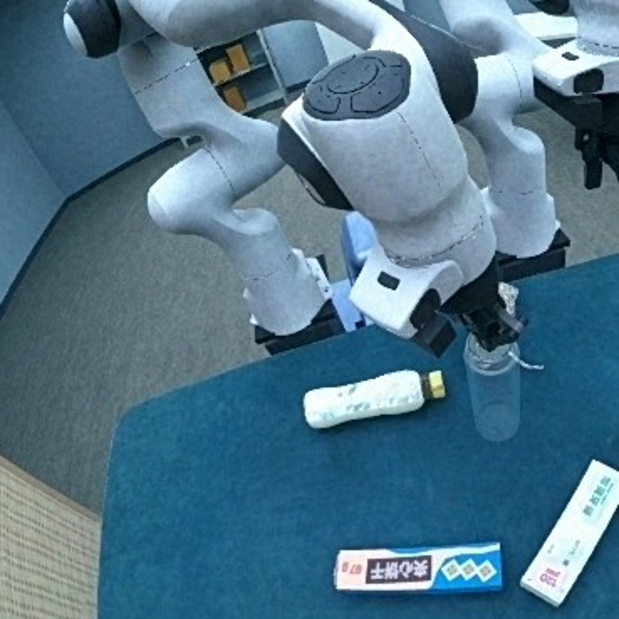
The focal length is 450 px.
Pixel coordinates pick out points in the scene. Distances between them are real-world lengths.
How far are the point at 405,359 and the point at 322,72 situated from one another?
570mm

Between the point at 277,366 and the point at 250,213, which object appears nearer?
the point at 250,213

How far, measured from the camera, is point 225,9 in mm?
359

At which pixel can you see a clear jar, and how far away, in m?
[492, 416], 0.542 m

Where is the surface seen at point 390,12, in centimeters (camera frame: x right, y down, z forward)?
(5.5, -25.9, 33.1)

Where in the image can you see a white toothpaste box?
(609, 490)

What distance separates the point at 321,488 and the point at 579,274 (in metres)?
0.606

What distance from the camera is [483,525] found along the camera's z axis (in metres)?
0.514

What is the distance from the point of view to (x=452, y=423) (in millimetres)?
639

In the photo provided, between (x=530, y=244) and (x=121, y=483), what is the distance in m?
0.933

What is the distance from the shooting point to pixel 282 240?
2.678 feet

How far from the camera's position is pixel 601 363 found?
60.3 cm

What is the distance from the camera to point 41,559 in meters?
0.849

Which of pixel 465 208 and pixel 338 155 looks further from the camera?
pixel 465 208

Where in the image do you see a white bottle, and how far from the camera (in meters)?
[376,401], 0.660 meters

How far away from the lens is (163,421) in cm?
88.1

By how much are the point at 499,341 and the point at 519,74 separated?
1.510 ft

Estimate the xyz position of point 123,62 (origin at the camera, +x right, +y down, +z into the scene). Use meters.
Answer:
(-0.284, -0.363, 0.569)

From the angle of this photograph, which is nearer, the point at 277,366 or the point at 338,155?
the point at 338,155

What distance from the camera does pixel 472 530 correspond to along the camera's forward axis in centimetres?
51.5
